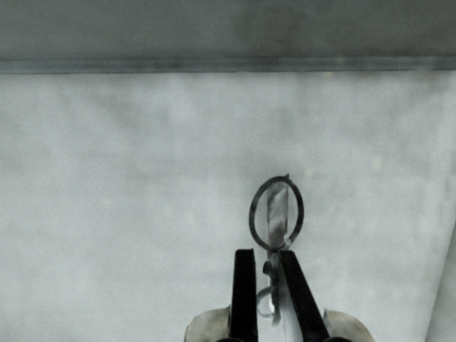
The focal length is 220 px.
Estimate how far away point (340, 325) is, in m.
0.058
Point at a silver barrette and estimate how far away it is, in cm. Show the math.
Position in the image: (275, 221)
Edge pixels: (276, 175), (276, 330)
Span in the image = 330 - 175 = 155 px
Real span ~ 6.1 cm
Depth = focal length * real span / span in the image = 220 * 6.1 / 155 = 8.7 cm
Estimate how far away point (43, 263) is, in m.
0.131
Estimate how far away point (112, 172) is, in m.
0.117
